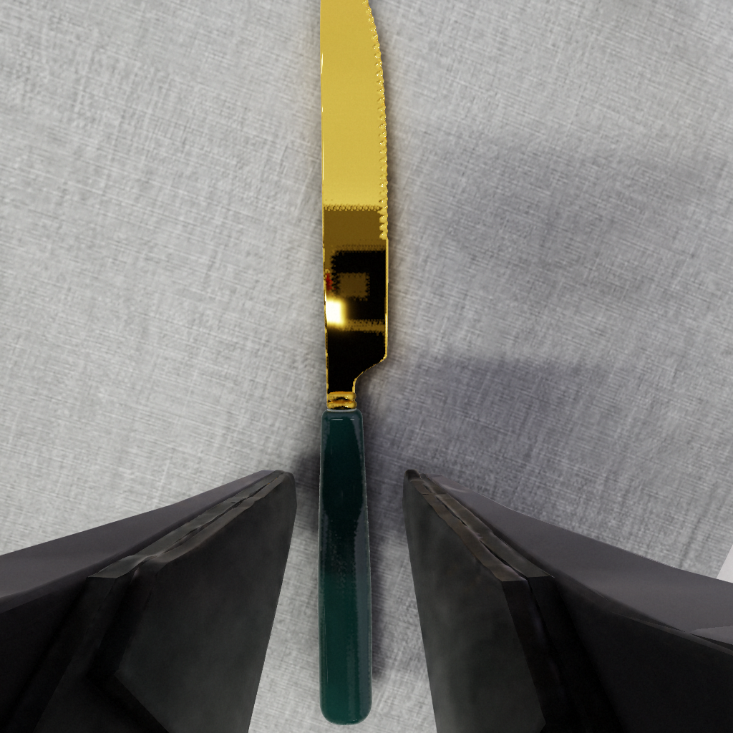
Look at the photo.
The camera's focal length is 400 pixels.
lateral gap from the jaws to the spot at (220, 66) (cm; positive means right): -3.2
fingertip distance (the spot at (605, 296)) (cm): 8.2
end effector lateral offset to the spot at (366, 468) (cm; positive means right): +0.4
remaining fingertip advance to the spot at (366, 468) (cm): 1.2
